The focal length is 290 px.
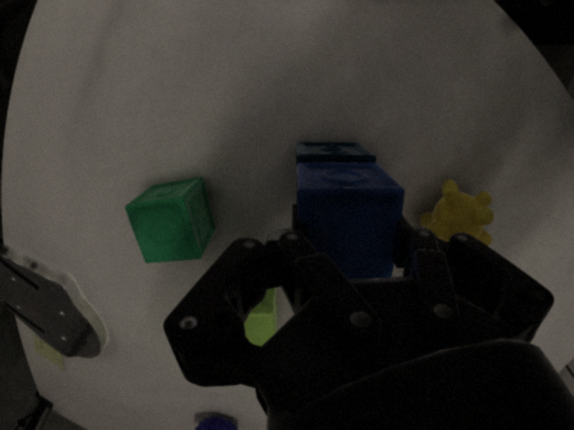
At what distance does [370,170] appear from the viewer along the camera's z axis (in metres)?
0.173

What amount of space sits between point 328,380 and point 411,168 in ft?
0.744

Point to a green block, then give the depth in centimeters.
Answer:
(186,210), 20.8 centimeters

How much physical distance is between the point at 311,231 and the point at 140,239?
5.94 inches

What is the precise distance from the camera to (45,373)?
1.440 feet

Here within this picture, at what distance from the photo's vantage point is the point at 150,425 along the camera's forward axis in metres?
0.490

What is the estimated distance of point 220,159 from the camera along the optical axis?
24.6 cm

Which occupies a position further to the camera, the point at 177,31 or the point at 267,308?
the point at 267,308

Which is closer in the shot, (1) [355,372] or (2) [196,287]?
(1) [355,372]

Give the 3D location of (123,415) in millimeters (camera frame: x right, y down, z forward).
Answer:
(-368, 451, 478)

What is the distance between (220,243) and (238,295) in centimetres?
18.3

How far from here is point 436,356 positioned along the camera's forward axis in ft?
0.133

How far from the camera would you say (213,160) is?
0.808ft

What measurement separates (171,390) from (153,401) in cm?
8.2

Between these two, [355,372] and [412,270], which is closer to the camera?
[355,372]

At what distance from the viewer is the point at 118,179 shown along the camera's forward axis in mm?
253

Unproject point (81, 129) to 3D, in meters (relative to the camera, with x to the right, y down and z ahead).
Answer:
(-0.202, -0.084, 0.230)

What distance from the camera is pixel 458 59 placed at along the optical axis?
0.203 metres

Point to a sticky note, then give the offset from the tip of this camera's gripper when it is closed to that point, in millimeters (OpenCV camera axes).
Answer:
(42,348), offset (-510, 259, 217)
